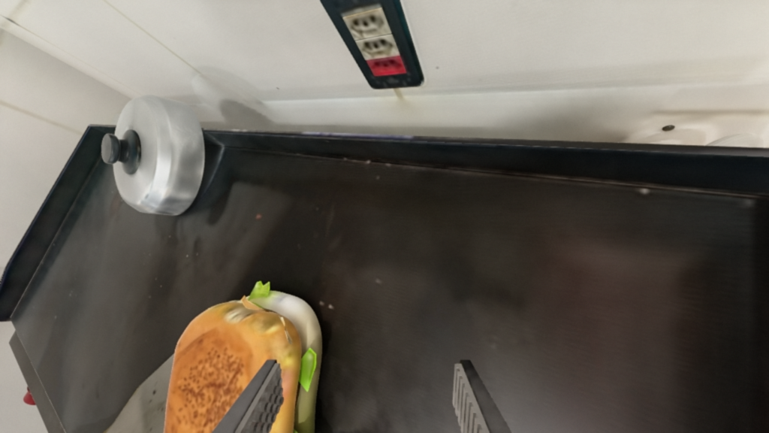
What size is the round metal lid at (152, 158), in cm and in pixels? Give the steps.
Actual span ≈ 15.8 cm
Edges: (147, 212), (158, 96)
Span in pixels = √((158 − 147)² + (212 − 96)²) = 117 px
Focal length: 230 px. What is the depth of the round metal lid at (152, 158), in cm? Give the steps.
Depth = focal length × actual span ÷ span in pixels = 230 × 15.8 ÷ 117 = 31.1 cm
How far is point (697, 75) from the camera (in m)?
0.18
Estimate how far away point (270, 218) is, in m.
0.29
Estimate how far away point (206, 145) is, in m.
0.39
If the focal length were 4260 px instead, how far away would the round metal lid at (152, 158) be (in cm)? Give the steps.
Depth = focal length × actual span ÷ span in pixels = 4260 × 15.8 ÷ 117 = 575.3 cm
